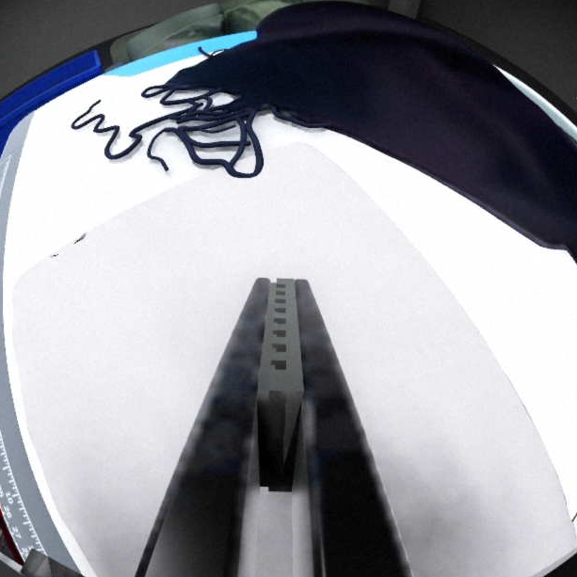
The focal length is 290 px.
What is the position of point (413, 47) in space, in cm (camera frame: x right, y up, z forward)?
(11.5, 21.9, 18.3)

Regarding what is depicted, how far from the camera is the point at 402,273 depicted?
0.106m

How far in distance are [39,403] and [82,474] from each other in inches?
1.30

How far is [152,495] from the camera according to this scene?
6.8 centimetres

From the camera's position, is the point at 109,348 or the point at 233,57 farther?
the point at 233,57

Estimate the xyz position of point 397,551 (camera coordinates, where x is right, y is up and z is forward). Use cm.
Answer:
(0.8, -1.9, 1.4)

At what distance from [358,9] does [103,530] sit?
0.435 metres

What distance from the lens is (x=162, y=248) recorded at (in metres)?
0.107

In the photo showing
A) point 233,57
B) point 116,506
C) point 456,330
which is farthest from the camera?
point 233,57

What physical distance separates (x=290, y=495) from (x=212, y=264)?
0.083 m

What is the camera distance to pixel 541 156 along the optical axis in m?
0.146

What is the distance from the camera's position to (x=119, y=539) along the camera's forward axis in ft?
0.190

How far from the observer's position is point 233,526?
0.053 feet

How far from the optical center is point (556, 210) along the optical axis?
0.132 m

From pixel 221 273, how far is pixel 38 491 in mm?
119

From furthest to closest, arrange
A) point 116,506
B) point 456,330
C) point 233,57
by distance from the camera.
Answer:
point 233,57 → point 456,330 → point 116,506

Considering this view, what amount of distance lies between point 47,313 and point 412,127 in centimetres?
22.0

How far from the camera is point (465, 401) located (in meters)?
0.084

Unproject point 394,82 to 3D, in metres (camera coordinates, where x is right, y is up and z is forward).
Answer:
(0.080, 0.155, 0.170)

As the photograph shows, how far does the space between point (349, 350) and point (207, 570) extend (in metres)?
0.084

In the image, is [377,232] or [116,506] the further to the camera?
[377,232]

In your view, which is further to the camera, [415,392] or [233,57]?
[233,57]

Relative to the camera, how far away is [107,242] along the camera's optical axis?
0.354ft
